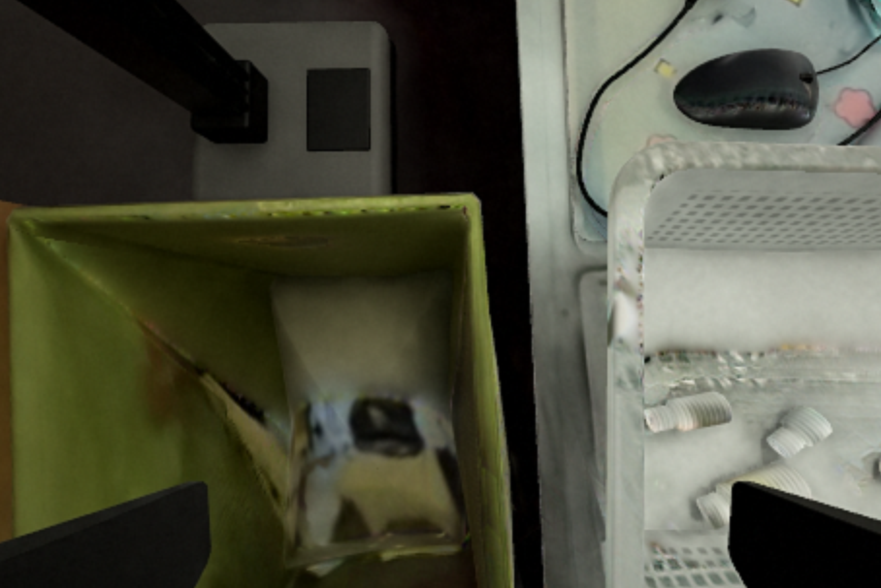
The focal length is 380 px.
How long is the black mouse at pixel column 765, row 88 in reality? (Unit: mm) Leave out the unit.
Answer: 114
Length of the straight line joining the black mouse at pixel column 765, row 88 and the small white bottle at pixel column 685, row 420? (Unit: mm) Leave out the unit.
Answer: 263
